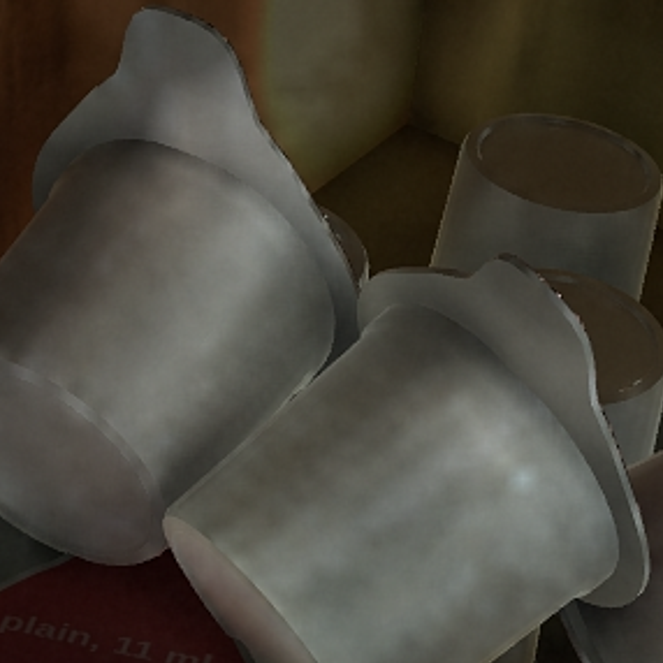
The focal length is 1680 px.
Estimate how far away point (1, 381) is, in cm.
13.4
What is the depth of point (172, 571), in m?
0.149
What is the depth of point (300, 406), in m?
0.133
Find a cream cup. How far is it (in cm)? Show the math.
Location: (411, 501)
Opposite edges: (333, 363), (502, 652)
Apparent size = √((502 - 333)² + (652 - 363)²) = 335 px
True size ≈ 2.7 cm
Distance from the camera = focal length × true size / apparent size = 1680 × 2.7 / 335 = 13.5 cm
